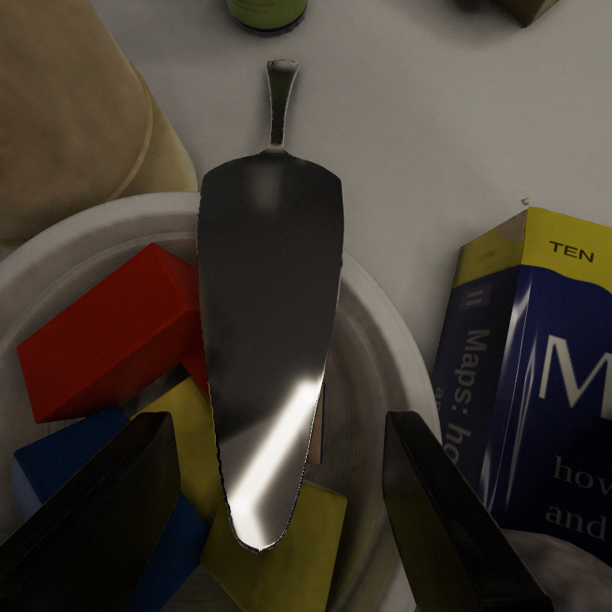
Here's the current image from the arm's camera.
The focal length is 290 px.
Forward distance along the tool axis, fingertips to the red block near (107, 336)?
2.4 centimetres

Left/right offset of the cake server near (255, 291) with respect to the end effector?
Left by 0.8 centimetres

Going 3 centimetres along the direction the fingers point: short of the cake server near (255, 291) still?
A) Yes
B) No
B) No

If the jaws kept going straight ahead, would they pass within 2.7 centimetres of the red block near (107, 336)?
A) Yes
B) No
B) No

What up/down adjustment of the end effector, in its own frame, centers it on the cake server near (255, 291)?
A) down by 3.3 centimetres
B) up by 3.3 centimetres
B) up by 3.3 centimetres

Tell me how the hand must move, in its own frame, to be at the point at (417, 206).
A) right by 6.7 centimetres, down by 6.9 centimetres and forward by 10.5 centimetres
B) right by 6.7 centimetres, up by 6.9 centimetres and forward by 10.5 centimetres
C) left by 6.7 centimetres, down by 6.9 centimetres and forward by 10.5 centimetres
D) left by 6.7 centimetres, up by 6.9 centimetres and forward by 10.5 centimetres
B) right by 6.7 centimetres, up by 6.9 centimetres and forward by 10.5 centimetres

